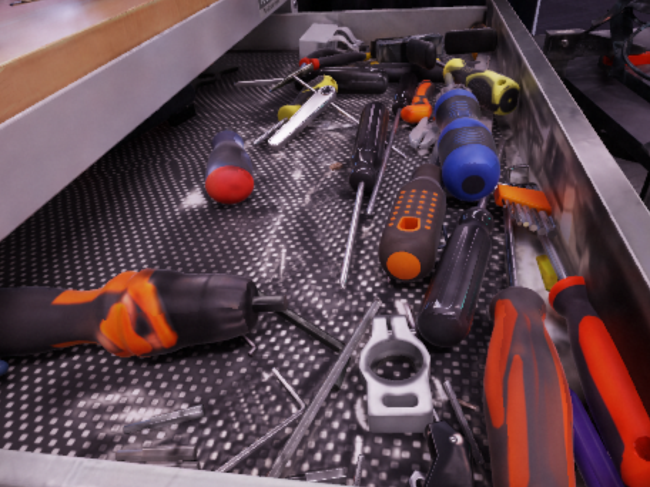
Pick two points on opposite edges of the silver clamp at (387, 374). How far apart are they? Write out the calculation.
Real size ≈ 2.8 cm
Edge pixels: (360, 376), (430, 371)
Size in pixels = √((430 - 360)² + (376 - 371)²) = 70 px
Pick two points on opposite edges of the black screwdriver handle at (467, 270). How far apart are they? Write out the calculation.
Real size ≈ 2.4 cm
Edge pixels: (437, 262), (484, 276)
Size in pixels = √((484 - 437)² + (276 - 262)²) = 49 px
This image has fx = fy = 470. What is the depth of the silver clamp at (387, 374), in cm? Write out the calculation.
Depth = focal length × real size / size in pixels = 470 × 2.8 / 70 = 18.8 cm
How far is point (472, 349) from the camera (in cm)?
21.7
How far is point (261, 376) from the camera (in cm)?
21.2
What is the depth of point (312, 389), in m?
0.20
